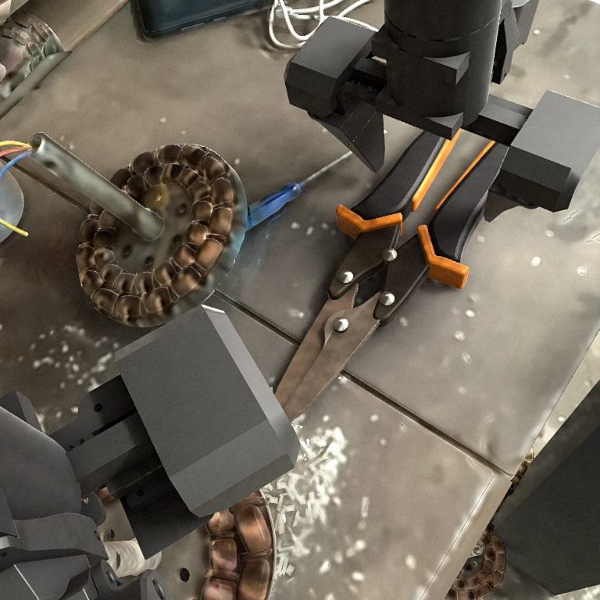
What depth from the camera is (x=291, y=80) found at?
0.397 meters

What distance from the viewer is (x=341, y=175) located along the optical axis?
0.494 meters

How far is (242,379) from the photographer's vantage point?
0.201 meters

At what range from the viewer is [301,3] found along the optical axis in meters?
0.588

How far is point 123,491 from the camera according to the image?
0.211 metres

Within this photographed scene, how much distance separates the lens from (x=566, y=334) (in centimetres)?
41.5

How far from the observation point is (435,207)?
0.471m

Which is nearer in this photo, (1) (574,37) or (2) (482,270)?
(2) (482,270)

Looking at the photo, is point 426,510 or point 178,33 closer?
point 426,510

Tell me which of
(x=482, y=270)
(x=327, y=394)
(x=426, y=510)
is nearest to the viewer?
(x=426, y=510)

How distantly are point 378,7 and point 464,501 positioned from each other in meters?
0.424

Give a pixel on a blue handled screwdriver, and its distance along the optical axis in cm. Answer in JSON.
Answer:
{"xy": [262, 209], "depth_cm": 47.2}

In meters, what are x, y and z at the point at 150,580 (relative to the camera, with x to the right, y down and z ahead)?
(-0.037, 0.070, 0.162)

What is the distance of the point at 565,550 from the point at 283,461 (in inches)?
30.31

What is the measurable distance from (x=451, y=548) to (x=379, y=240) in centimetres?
19.9

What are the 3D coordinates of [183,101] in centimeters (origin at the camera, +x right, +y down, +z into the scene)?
(-9.8, -16.8, 54.9)

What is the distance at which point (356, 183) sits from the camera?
48.9cm

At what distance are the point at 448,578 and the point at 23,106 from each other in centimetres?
50.3

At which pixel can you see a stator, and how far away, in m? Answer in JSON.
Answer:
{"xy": [131, 275], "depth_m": 0.426}

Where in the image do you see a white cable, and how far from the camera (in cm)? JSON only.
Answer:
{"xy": [274, 12], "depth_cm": 55.9}
